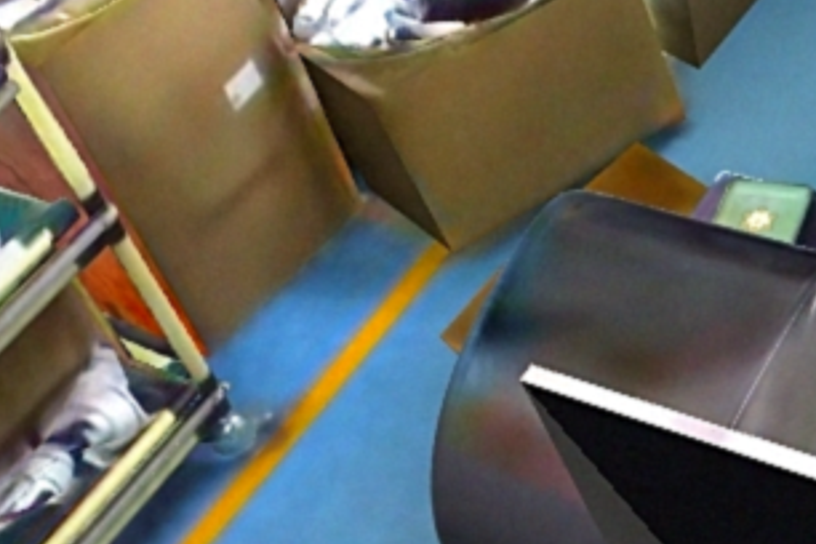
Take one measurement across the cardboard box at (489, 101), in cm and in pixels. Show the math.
True size ≈ 54.2 cm
Endpoints: (349, 152), (658, 40)
Size in pixels = √((658 - 349)² + (152 - 40)²) = 329 px
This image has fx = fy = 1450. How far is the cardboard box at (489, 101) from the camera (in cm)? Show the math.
Distance from the camera = focal length · true size / size in pixels = 1450 · 54.2 / 329 = 238.9 cm
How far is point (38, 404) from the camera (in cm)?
203.0
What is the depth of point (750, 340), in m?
0.873
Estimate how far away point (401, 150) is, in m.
2.234
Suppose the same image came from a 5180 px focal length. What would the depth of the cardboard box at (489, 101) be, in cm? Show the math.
Distance from the camera = focal length · true size / size in pixels = 5180 · 54.2 / 329 = 853.4 cm
